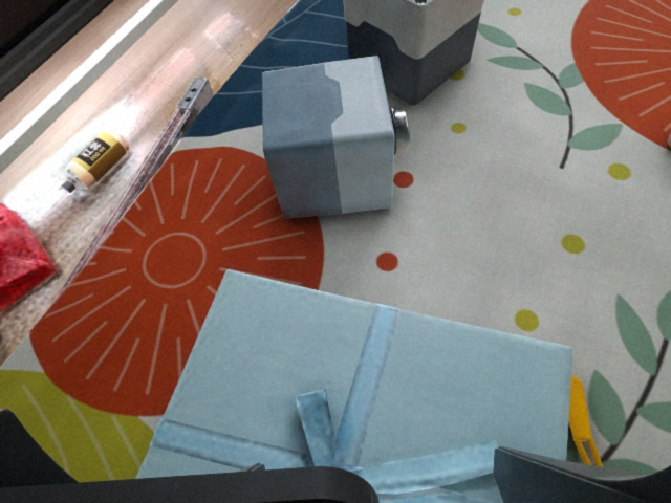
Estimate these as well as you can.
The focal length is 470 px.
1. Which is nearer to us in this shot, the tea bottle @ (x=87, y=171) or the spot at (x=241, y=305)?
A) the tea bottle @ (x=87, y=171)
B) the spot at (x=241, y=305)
B
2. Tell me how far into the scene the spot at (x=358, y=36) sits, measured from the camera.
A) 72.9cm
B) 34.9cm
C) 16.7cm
B
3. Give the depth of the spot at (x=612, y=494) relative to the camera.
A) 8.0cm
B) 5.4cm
A
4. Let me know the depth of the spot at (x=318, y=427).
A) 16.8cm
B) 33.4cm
A
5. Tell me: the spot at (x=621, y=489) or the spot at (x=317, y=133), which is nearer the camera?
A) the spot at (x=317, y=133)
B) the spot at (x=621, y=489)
B
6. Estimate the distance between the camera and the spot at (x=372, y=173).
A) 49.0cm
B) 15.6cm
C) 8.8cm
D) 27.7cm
D
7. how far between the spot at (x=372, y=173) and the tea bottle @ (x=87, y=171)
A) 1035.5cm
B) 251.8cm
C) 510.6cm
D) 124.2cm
D
